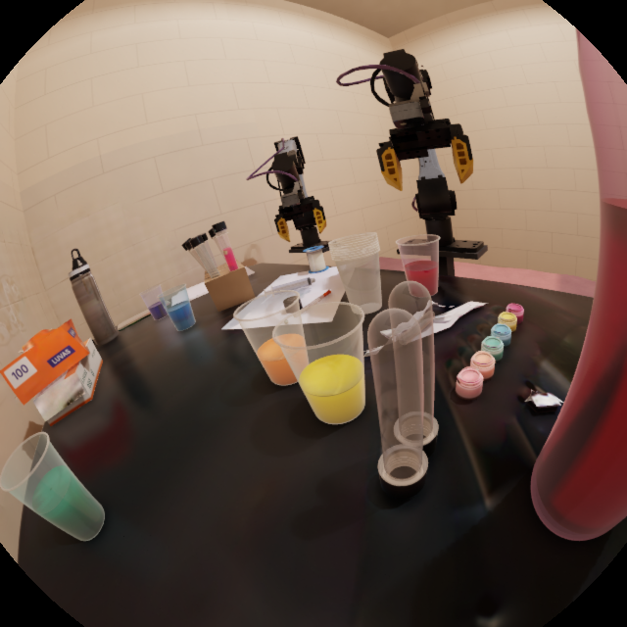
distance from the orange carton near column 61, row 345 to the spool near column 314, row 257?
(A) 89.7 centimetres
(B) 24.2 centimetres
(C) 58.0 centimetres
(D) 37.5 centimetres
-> (C) 58.0 centimetres
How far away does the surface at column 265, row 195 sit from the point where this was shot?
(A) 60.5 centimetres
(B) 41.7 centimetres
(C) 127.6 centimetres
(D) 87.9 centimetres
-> (C) 127.6 centimetres
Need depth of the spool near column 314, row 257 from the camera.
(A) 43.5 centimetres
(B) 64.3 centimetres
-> (B) 64.3 centimetres
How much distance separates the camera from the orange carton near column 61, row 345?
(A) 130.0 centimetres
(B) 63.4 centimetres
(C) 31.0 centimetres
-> (C) 31.0 centimetres
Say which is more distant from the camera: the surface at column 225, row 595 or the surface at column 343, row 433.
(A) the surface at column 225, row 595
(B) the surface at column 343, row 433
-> (B) the surface at column 343, row 433
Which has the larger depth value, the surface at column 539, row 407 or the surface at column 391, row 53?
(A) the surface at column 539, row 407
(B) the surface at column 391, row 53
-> (B) the surface at column 391, row 53
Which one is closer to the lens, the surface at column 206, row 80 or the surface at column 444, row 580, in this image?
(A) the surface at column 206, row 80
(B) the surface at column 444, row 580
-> (B) the surface at column 444, row 580
